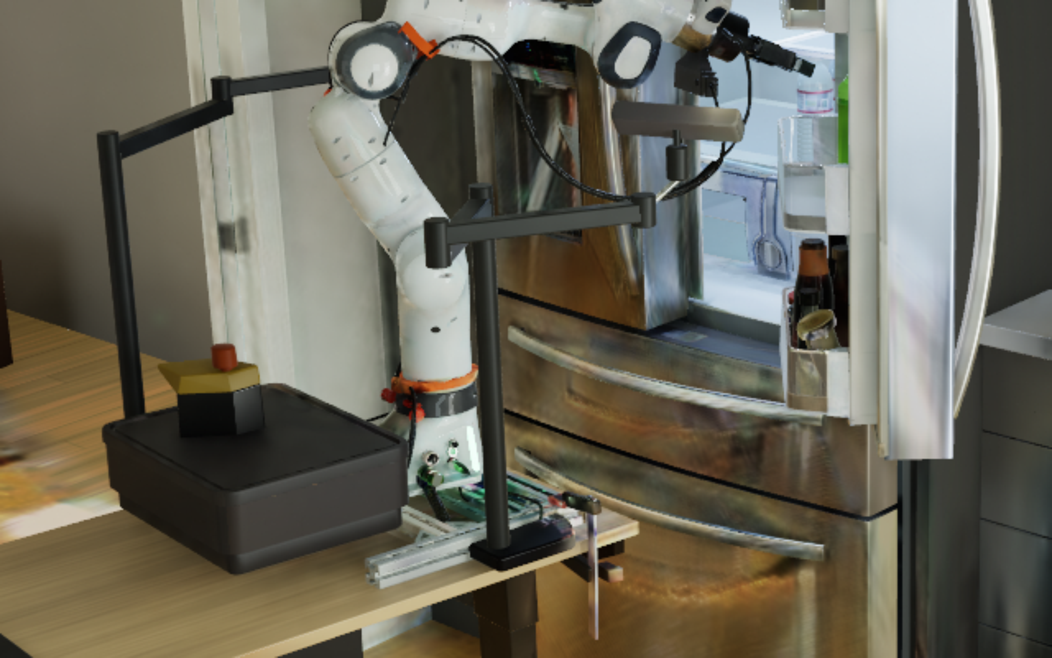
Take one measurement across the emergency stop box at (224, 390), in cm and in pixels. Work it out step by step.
True span ≈ 12.8 cm
Opposite edges: (177, 406), (259, 379)
Apparent span = √((259 - 177)² + (406 - 379)²) = 86 px
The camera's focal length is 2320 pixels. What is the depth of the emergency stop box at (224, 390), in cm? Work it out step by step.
Distance from the camera = focal length · true span / apparent span = 2320 · 12.8 / 86 = 345.3 cm
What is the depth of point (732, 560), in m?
4.00
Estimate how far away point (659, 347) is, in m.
3.99
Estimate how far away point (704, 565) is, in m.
4.05
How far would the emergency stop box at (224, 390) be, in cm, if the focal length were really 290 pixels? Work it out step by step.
Distance from the camera = focal length · true span / apparent span = 290 · 12.8 / 86 = 43.2 cm
